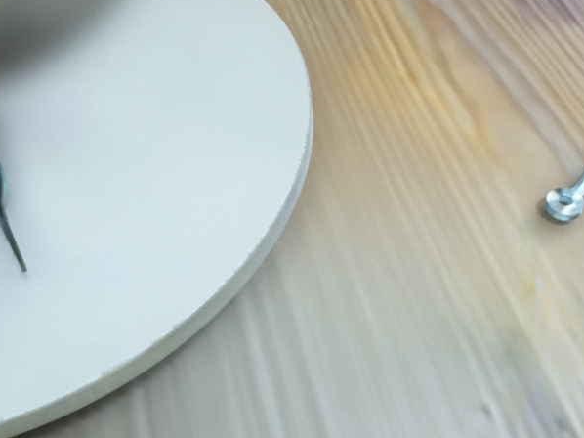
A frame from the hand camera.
(1) Checking: how far is the spot at [101, 3] from my camera right now?
Solution: 9.8 inches
(2) Taking 20 inches as the threshold, is the spot at [261, 19] beyond it from the camera? Return a boolean.
Solution: false
(3) Between the spot at [47, 226] and the spot at [71, 381], which is at greater depth?
Solution: the spot at [47, 226]
(4) I'd like the distance from the camera to the spot at [165, 1].
Solution: 9.8 inches
(5) Please verify whether the lens is less than 20 inches from the spot at [271, 122]. Return a boolean.
Solution: true
